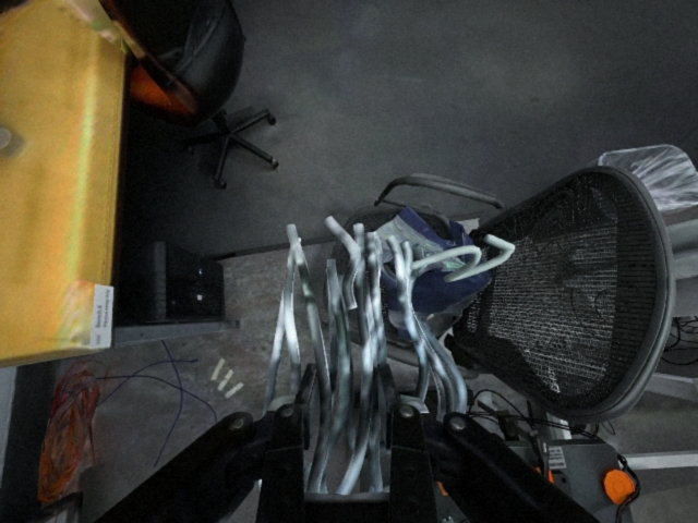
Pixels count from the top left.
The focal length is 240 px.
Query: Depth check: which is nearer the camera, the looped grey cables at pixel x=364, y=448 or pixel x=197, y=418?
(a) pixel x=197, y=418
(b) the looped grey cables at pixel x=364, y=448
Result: (b)
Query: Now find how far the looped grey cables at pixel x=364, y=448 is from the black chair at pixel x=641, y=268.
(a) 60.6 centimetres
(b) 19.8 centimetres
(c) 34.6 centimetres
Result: (a)
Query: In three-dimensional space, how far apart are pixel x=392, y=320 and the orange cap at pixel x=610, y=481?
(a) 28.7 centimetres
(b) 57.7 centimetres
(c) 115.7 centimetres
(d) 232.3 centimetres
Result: (b)
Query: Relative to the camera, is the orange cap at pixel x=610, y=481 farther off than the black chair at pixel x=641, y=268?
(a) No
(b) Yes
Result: (b)
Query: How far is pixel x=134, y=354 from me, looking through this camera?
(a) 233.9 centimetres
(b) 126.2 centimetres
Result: (b)
